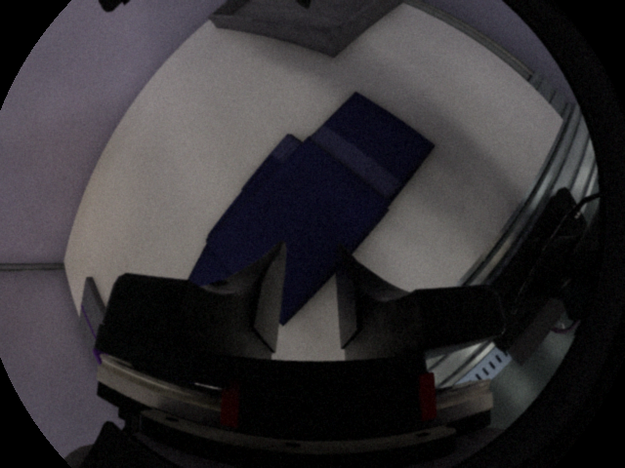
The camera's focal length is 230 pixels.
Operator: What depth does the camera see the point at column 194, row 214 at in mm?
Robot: 293 millimeters.
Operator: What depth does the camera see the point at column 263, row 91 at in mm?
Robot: 280 millimeters.
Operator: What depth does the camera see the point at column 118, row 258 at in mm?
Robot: 345 millimeters.
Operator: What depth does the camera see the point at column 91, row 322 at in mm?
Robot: 354 millimeters.
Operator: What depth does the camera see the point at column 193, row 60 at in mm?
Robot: 332 millimeters.
